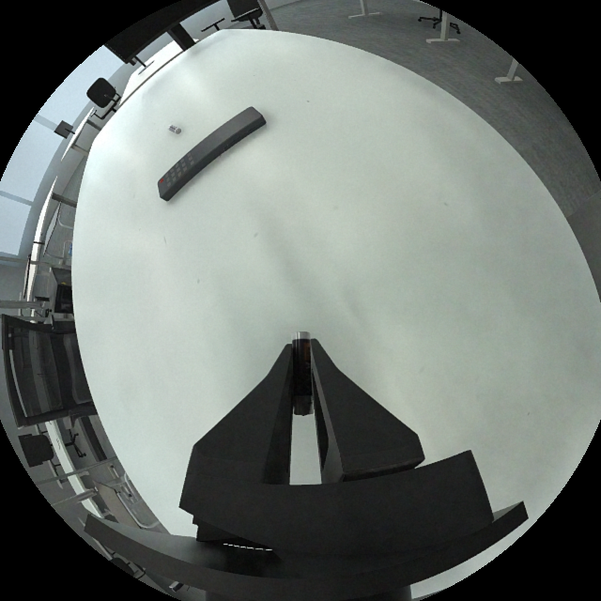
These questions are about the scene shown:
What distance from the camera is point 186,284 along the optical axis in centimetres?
19.7

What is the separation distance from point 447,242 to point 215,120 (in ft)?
1.037

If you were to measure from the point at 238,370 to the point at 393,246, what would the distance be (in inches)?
6.16

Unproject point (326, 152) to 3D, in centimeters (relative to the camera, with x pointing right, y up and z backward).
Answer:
(2.3, 13.4, -17.1)

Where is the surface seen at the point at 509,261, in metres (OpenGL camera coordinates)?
(0.168, 0.031, -0.121)

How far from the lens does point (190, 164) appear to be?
0.200 m

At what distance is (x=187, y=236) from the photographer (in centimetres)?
20.3

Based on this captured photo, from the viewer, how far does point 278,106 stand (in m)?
0.193

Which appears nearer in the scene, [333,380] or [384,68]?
[333,380]

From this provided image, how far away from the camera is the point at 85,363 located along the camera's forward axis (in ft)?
0.868

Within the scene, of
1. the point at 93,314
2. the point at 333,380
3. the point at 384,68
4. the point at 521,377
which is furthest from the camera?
the point at 93,314

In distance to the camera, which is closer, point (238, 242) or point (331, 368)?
point (331, 368)

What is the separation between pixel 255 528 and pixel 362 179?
20.6cm

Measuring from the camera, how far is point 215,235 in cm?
19.3

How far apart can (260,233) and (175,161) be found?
0.199m

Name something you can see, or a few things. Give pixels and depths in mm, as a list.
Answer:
- dark grey remote control (212, 142): 194 mm

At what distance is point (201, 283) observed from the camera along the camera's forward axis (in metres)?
0.192

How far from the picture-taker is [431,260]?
0.463ft
